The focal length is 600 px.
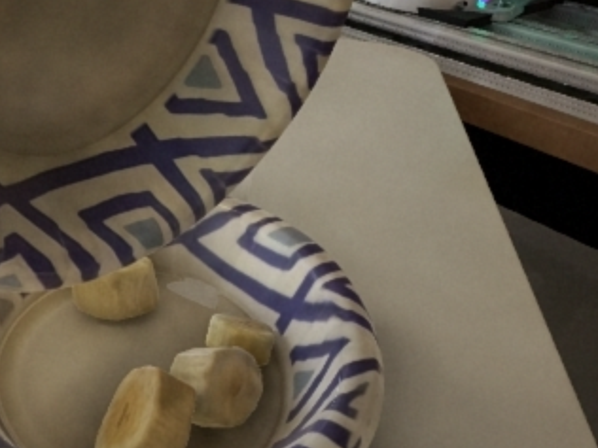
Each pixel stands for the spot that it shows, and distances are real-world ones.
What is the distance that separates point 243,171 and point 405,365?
0.104m

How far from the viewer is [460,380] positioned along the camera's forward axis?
254 millimetres

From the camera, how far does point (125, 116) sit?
18.4cm

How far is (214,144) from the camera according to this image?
193 millimetres

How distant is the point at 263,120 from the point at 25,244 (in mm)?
88

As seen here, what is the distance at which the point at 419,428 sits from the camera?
0.756 ft

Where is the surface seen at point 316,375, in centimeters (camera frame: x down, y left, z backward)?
(4.7, -0.3, -20.6)

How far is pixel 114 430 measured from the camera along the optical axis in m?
0.174

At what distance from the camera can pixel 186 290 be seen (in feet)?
0.824

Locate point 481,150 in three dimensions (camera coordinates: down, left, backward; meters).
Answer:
(-0.069, -0.151, -0.591)

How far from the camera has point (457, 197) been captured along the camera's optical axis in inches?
14.56

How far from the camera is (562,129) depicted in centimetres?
53.2

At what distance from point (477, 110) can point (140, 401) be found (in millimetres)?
462

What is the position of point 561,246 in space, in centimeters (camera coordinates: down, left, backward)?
(4.0, -61.8, -176.8)

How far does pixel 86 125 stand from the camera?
174mm
